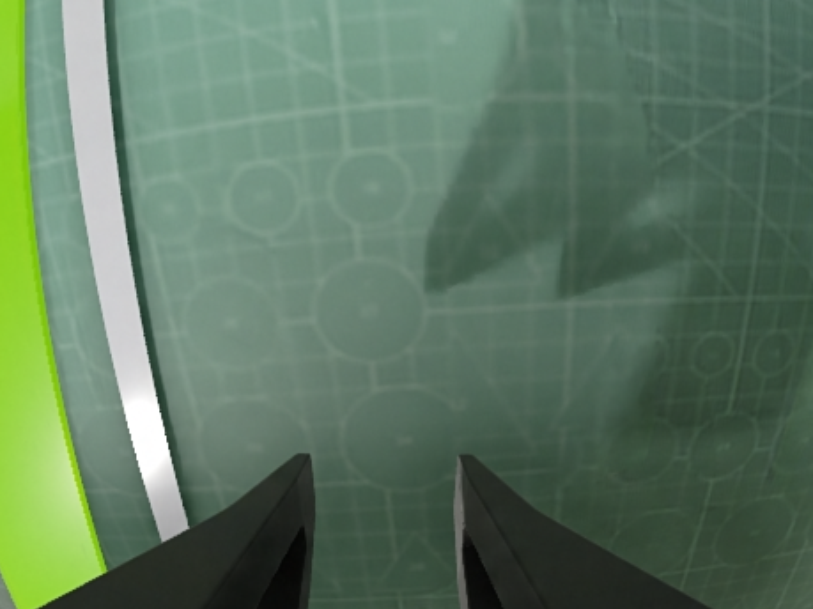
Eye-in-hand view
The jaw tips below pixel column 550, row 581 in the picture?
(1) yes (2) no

2

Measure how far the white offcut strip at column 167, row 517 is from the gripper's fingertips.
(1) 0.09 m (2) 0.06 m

1

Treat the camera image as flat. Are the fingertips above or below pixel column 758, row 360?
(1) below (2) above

1

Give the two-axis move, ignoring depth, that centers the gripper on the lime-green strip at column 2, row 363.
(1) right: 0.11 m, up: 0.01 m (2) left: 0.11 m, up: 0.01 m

2

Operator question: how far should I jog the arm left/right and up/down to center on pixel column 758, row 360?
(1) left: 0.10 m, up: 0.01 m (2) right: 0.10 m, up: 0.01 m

2

